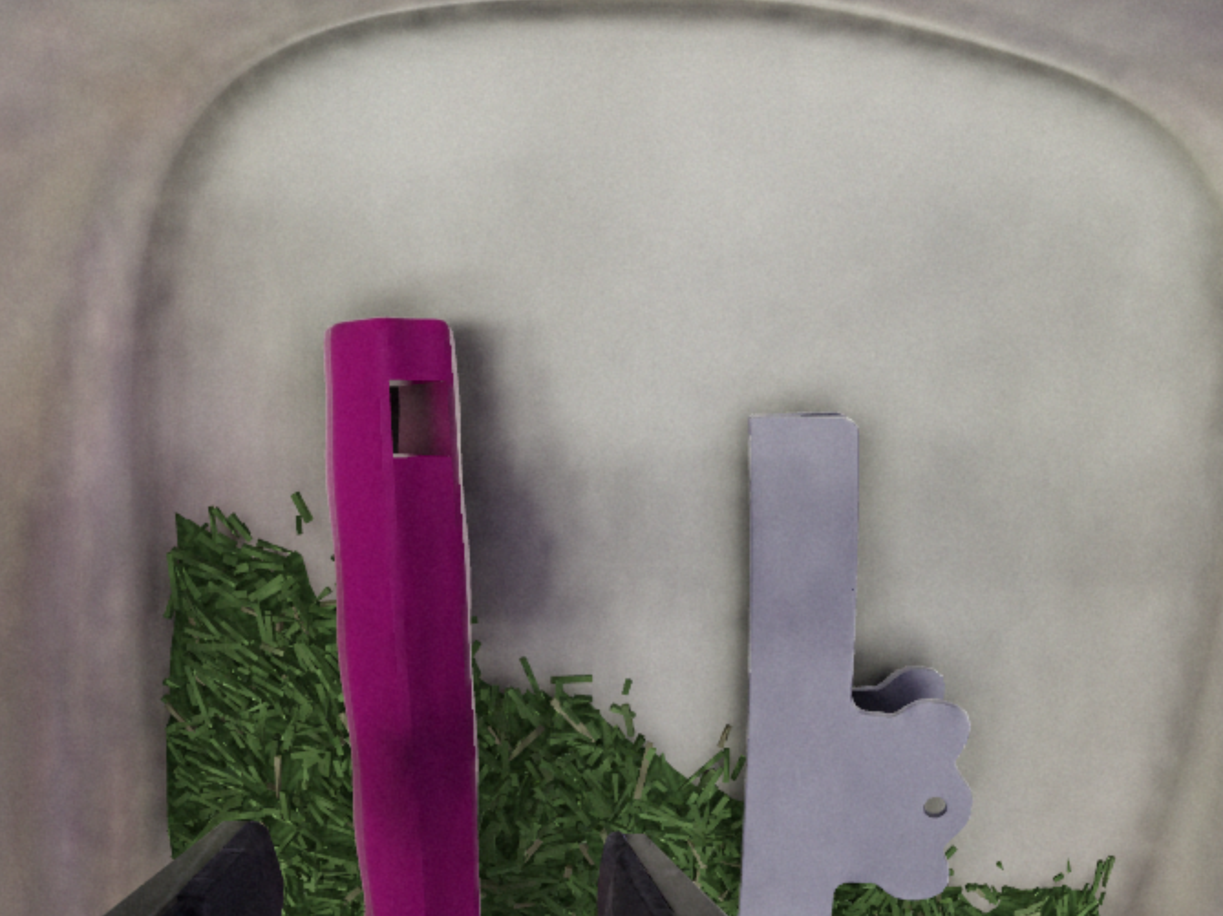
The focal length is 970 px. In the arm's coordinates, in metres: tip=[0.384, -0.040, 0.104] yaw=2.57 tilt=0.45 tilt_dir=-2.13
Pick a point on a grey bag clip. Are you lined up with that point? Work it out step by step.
Grey bag clip: at (878, 763)
Going straight down, the gripper lands at: (445, 705)
Offset right in the image ≈ 0.082 m
Offset up in the image ≈ -0.022 m
Image right, in the arm's axes = (cos(yaw), sin(yaw)) = (cos(2.57), sin(2.57)) = (-0.841, 0.541)
Image up, in the arm's axes = (-sin(yaw), cos(yaw)) = (-0.541, -0.841)
Move = offset right * image right + offset up * image up = 0.082 * (-0.841, 0.541) + (-0.022) * (-0.541, -0.841) = (-0.057, 0.063) m
Goal = tip + move = (0.384, -0.040) + (-0.057, 0.063) = (0.327, 0.023) m
Length of the move = sqrt((-0.057)^2 + 0.063^2) = 0.085 m
Lined up (within 0.02 m)? 0.085 >= 0.02, so no
